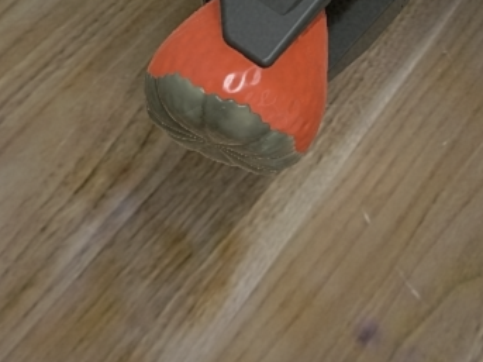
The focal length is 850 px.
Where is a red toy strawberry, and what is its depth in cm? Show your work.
Position in the image: (200, 117)
Endpoints: (146, 73), (326, 96)
Size in pixels = √((326 - 146)² + (96 - 73)²) = 181 px
Physical size ≈ 4.1 cm
Distance from the camera = focal length × physical size / size in pixels = 850 × 4.1 / 181 = 19.3 cm
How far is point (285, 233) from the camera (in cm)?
34.5
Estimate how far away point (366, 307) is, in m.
0.334
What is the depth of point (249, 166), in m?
0.204
